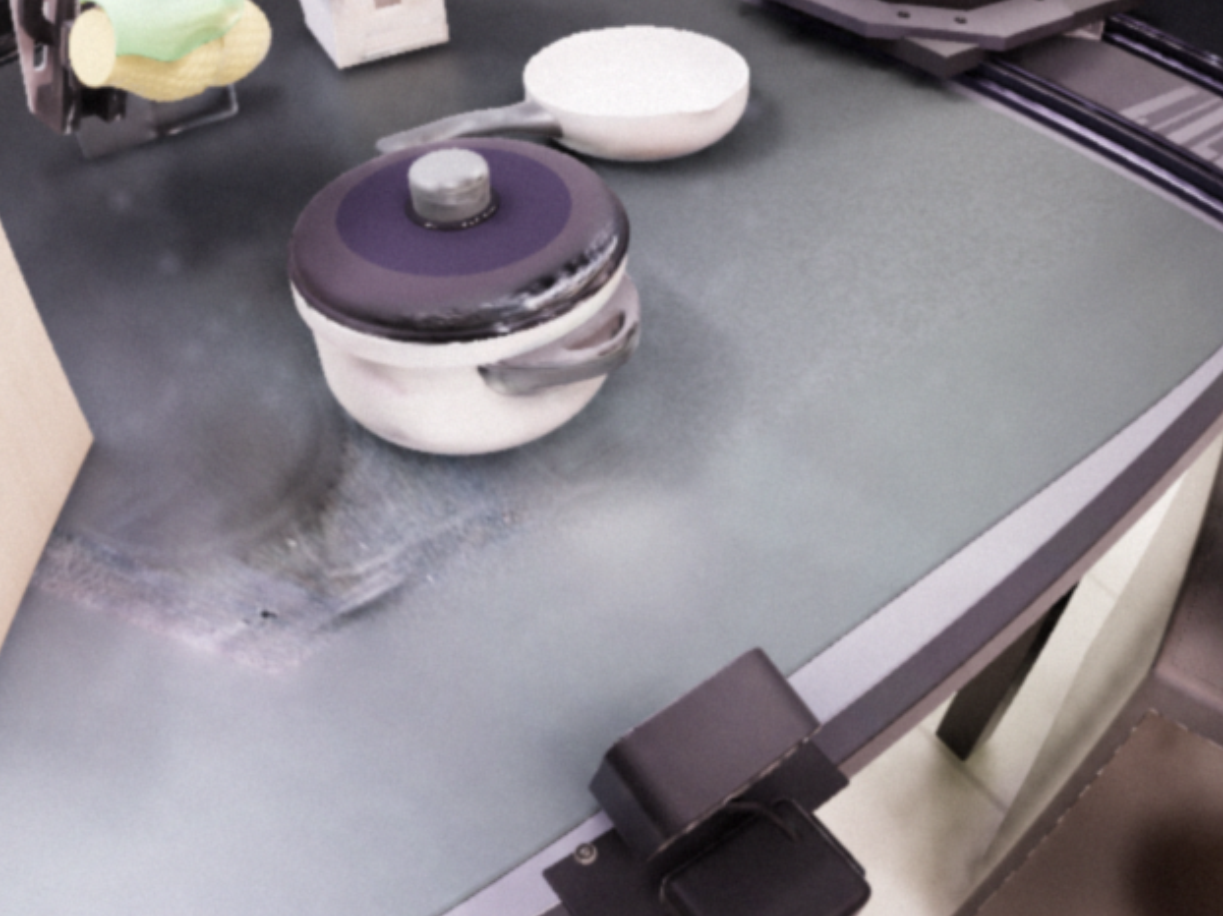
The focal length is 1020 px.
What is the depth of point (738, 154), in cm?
49.5
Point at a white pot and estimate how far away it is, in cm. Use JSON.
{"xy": [549, 384], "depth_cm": 31.6}
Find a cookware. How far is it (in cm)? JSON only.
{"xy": [455, 219], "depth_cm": 33.3}
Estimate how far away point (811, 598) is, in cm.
29.4
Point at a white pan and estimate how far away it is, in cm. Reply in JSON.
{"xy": [581, 87], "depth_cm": 55.7}
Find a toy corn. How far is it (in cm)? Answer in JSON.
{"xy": [195, 12], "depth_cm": 28.9}
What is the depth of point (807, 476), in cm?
33.1
